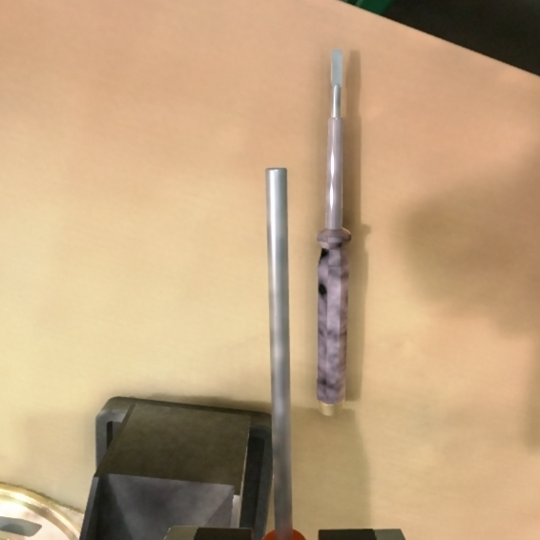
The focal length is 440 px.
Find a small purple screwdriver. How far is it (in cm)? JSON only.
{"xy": [333, 231], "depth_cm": 15.1}
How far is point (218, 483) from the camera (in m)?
0.14
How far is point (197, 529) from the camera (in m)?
0.08
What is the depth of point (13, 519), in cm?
19.5
